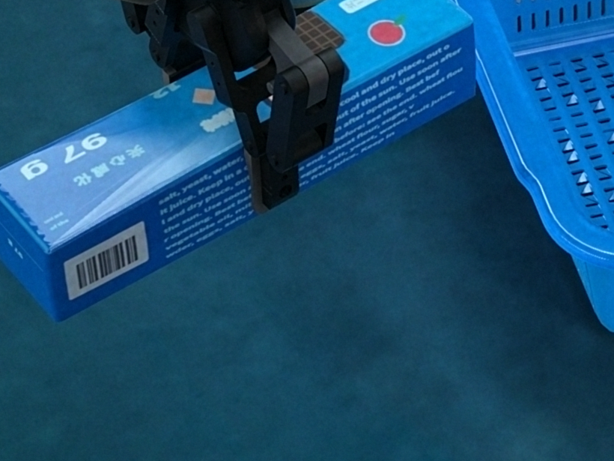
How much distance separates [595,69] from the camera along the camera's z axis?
3.993ft

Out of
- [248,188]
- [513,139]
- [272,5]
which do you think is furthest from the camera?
[513,139]

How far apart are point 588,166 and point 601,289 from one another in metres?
0.120

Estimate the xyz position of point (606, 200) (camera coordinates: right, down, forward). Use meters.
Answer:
(0.148, -0.015, 1.158)

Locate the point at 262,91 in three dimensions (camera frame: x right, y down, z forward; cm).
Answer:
(-1.8, -5.5, 92.6)

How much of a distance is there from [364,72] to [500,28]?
143mm

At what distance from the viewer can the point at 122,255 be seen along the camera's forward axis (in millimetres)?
939

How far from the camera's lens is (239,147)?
3.108 ft

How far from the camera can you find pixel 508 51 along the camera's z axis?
3.561 feet

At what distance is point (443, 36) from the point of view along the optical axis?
0.986 m

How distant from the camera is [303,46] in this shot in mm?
889

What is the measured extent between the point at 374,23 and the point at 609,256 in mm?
142

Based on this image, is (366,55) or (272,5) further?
(366,55)

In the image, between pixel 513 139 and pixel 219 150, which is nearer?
pixel 219 150

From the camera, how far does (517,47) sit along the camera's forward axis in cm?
122.4

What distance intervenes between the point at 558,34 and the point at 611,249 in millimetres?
247

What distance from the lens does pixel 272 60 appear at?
0.937 m
